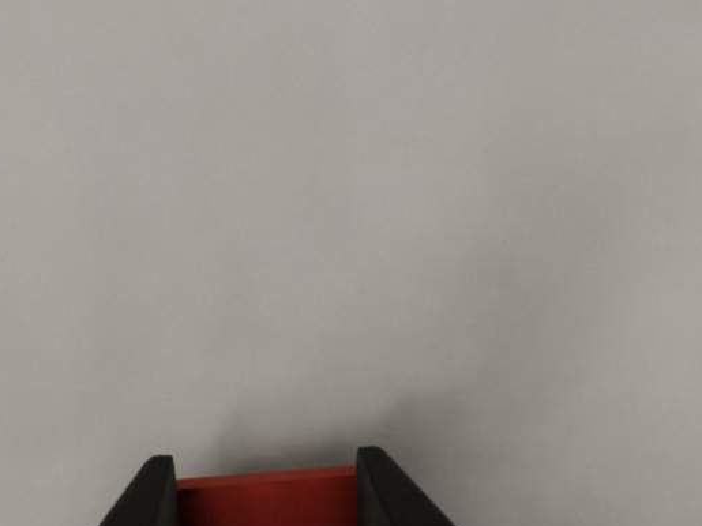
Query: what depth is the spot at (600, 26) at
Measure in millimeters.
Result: It's about 142 mm away.
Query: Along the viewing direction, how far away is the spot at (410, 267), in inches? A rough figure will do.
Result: Maybe 5 in.
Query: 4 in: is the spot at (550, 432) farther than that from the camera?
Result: Yes
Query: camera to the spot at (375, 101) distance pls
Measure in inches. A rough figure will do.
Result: About 5 in.
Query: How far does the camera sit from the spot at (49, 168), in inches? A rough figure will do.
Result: 5 in from the camera.
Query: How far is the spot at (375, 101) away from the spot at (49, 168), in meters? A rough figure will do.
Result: They're about 0.05 m apart.
